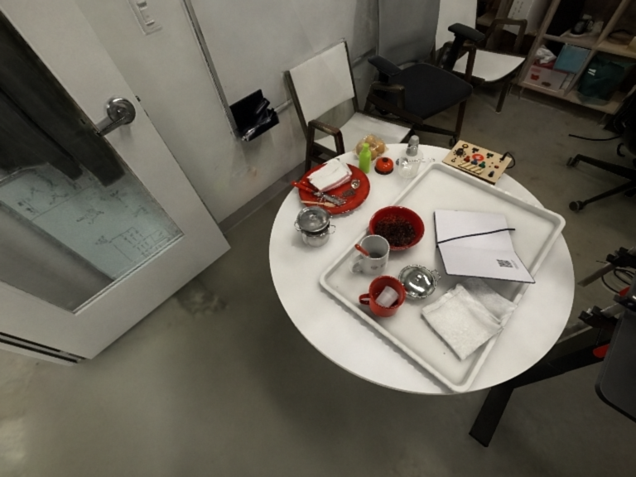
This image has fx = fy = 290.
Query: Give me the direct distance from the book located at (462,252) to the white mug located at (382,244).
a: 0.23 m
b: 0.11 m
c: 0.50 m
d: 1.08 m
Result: a: 0.23 m
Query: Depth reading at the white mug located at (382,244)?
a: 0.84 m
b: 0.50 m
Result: a: 0.84 m
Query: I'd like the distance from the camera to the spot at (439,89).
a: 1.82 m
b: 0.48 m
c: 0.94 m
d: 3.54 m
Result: a: 1.82 m
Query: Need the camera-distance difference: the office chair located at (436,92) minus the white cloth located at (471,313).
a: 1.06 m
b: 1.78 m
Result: a: 1.06 m
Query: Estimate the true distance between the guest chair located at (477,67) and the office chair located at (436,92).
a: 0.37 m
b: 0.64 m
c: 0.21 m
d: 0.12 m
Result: b: 0.64 m
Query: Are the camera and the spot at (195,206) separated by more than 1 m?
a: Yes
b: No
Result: a: Yes
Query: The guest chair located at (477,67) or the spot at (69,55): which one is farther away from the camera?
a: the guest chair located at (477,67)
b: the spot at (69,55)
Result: a: the guest chair located at (477,67)
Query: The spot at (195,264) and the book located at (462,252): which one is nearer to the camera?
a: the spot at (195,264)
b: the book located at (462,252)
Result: b: the book located at (462,252)
